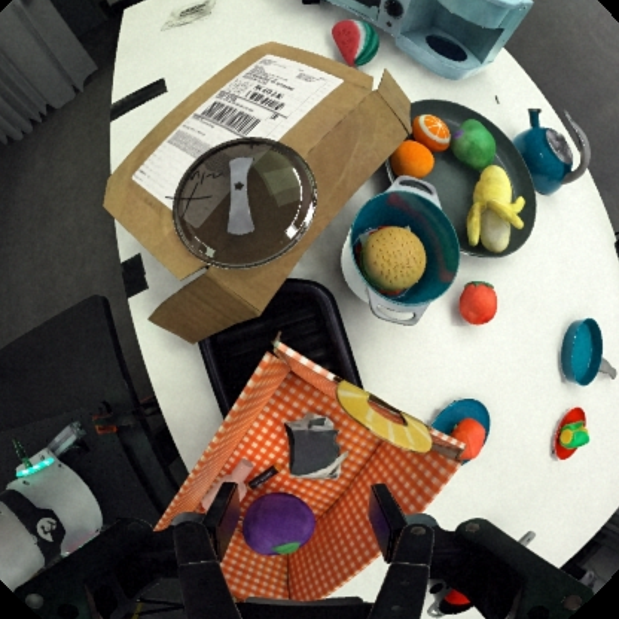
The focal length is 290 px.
Input: Range to the glass lid seen at <274, 209> in millimeters?
Output: 191 millimetres
Input: I want the one farther from the camera, the blue pot seen at <436, 234> or the point at <335, 380>.
Output: The blue pot seen at <436, 234>
Input: Depth of the brown cardboard box seen at <259, 92> from the viewer in millimeters?
Output: 216 millimetres
Input: Distance of the toy hamburger seen at <384, 273> from the lens in millimeters?
Output: 274 millimetres
Input: Would you say the point at <411, 517> or the yellow toy seen at <487, 219> is farther from the camera?
Output: The yellow toy seen at <487, 219>
Input: camera to the blue kettle seen at <554, 174> distance pls
I need it in millimeters.
Output: 302 millimetres
